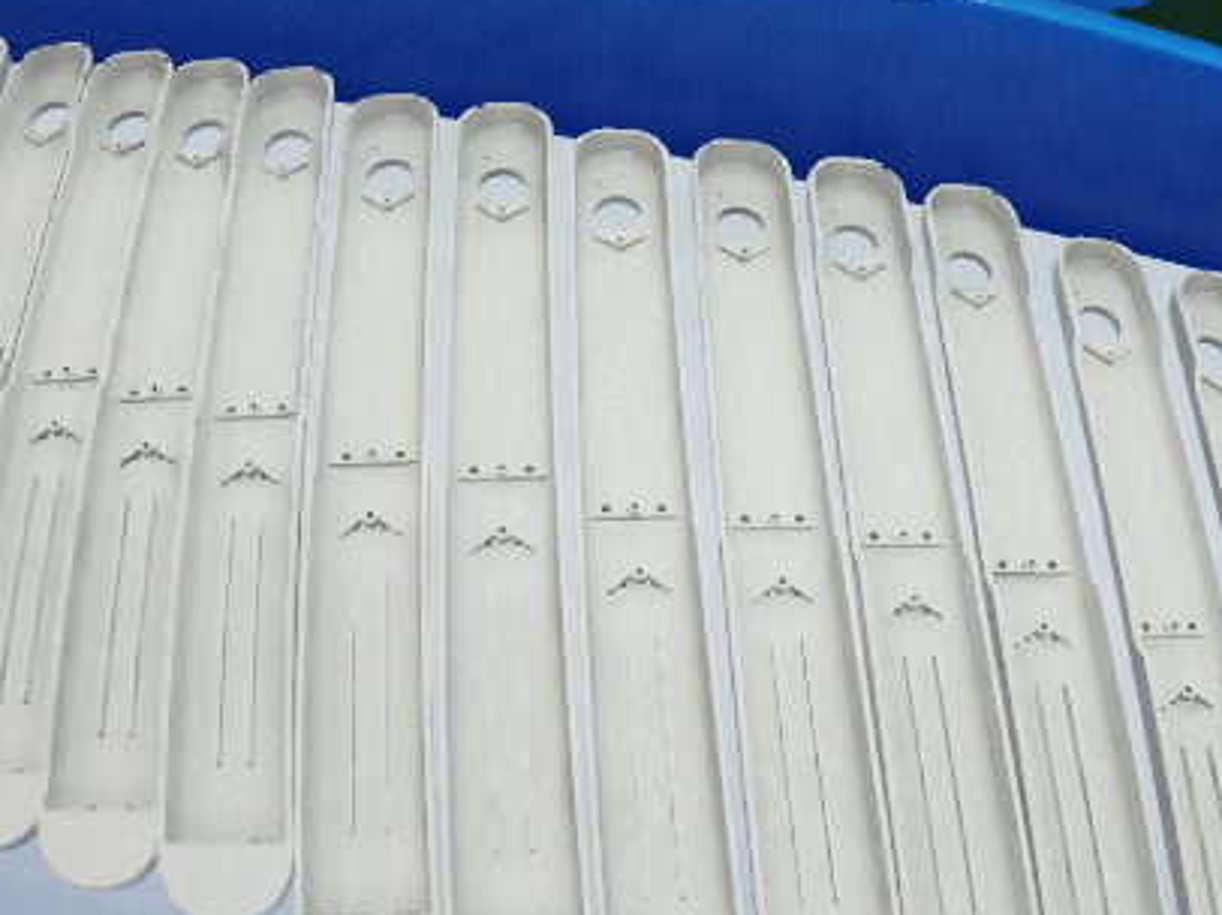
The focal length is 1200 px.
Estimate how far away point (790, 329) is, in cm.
31.4
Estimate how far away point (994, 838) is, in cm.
24.2
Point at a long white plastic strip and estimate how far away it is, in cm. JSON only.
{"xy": [618, 459], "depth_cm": 28.4}
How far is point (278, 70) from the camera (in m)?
0.33
